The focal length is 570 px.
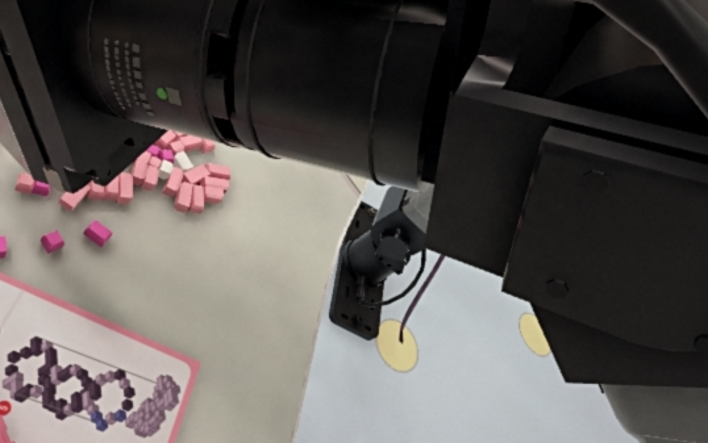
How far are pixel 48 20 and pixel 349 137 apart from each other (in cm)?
8.9

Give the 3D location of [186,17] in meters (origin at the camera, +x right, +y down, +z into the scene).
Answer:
(-0.042, -0.051, 0.134)

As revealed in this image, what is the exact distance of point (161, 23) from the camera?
0.14 meters

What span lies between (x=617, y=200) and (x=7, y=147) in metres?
0.20

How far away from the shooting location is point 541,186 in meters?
0.10

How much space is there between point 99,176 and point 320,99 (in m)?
0.09

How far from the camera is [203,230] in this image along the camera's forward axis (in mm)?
339

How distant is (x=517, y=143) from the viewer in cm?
10.0

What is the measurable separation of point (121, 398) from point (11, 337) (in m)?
0.06

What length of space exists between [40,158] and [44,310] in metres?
0.11

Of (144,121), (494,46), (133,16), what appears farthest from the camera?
(144,121)

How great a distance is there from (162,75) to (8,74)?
5.9 cm

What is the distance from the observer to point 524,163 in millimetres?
102

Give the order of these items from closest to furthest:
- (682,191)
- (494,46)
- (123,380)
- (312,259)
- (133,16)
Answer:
(682,191)
(494,46)
(133,16)
(123,380)
(312,259)

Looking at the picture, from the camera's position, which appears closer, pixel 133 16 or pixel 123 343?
pixel 133 16

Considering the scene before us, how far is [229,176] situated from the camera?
36.2 cm

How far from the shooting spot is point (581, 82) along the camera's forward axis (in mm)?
99

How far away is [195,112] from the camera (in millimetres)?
146

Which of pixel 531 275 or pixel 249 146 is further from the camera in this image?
pixel 249 146

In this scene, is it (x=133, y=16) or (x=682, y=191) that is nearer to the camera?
(x=682, y=191)

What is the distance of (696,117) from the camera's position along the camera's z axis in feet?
0.31

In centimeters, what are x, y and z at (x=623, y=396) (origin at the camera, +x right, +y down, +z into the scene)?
(5.6, 3.6, 13.2)

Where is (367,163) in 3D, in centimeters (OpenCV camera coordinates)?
(0.3, -1.4, 13.9)
